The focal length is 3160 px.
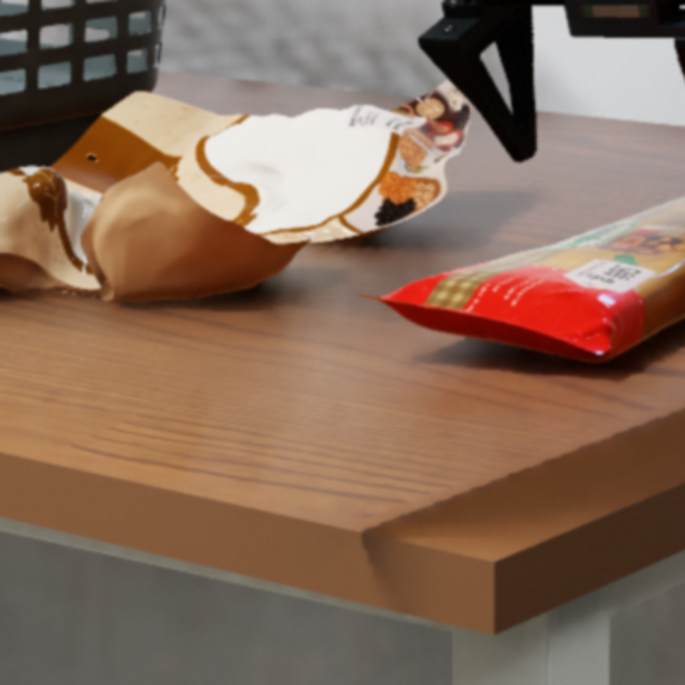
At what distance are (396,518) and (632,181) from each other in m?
0.67

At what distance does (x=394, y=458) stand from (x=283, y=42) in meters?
0.95

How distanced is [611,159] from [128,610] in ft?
2.12

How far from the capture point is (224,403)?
4.173 ft

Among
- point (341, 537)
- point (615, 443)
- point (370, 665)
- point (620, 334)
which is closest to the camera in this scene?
point (341, 537)

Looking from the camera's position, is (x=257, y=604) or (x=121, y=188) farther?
(x=257, y=604)

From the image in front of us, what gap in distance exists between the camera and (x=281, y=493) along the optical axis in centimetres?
114.4

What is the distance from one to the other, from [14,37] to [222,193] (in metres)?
0.65

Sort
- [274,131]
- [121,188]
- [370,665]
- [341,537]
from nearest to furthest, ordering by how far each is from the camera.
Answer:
[341,537] < [121,188] < [274,131] < [370,665]

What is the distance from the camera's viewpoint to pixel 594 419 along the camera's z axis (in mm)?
1244

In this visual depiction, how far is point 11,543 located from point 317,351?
1043mm

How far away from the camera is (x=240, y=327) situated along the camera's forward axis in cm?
140.4

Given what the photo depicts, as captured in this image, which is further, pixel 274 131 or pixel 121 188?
pixel 274 131

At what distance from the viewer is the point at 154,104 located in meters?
1.74

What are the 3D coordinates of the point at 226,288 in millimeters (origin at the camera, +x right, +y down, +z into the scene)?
(-54, -25, 1459)

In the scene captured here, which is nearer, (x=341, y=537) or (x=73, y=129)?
(x=341, y=537)

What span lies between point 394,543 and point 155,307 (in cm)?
38.4

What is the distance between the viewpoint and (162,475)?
45.95 inches

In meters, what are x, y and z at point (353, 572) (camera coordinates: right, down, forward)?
(0.004, 0.080, 1.101)

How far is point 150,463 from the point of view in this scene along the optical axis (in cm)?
118.4

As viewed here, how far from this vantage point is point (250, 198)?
5.385ft

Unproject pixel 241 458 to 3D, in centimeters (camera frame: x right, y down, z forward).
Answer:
(-3.8, 4.4, 119.0)

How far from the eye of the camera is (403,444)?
3.963 ft
